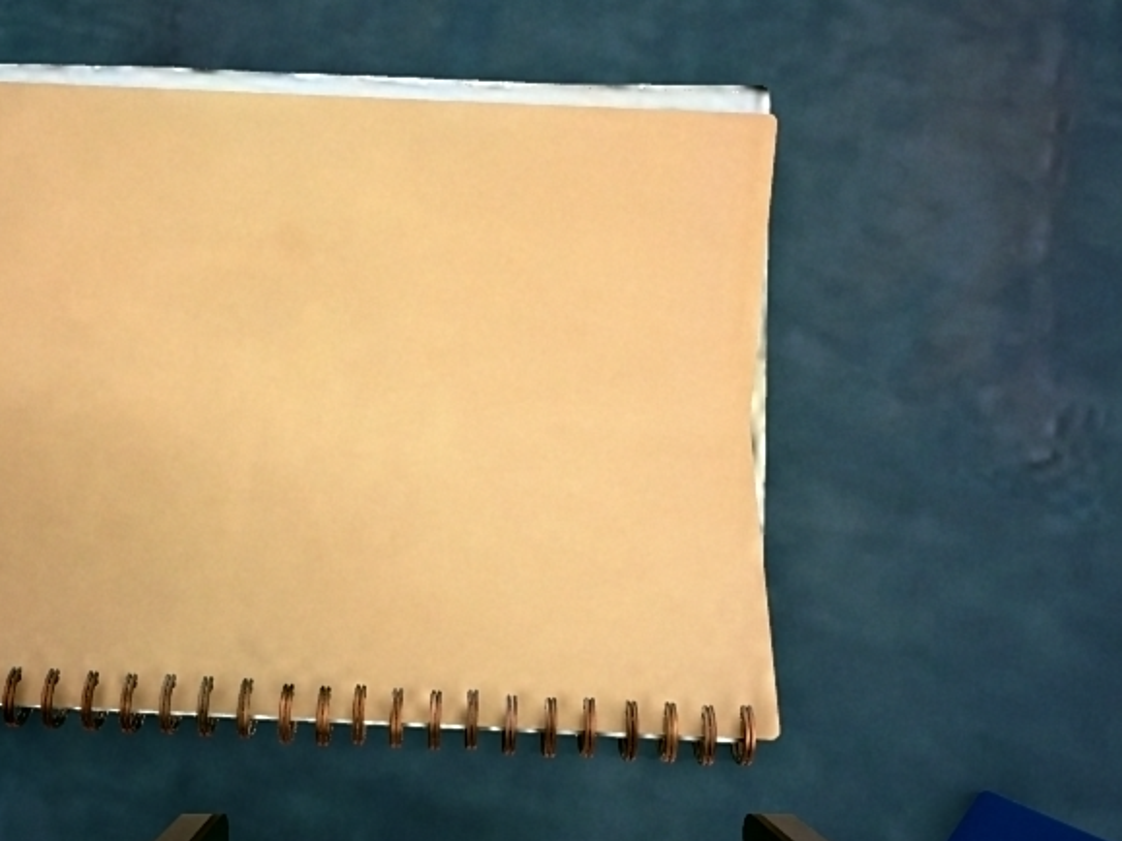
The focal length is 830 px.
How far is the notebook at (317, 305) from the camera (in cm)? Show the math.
Real size ≈ 15.1 cm
Endpoints: (305, 720), (325, 75)
Size in the image = √((325 - 305)² + (720 - 75)²) = 645 px
Depth = focal length × real size / size in the image = 830 × 15.1 / 645 = 19.4 cm
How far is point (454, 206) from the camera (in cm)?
19.6
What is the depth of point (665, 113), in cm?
19.8
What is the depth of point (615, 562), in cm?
18.6
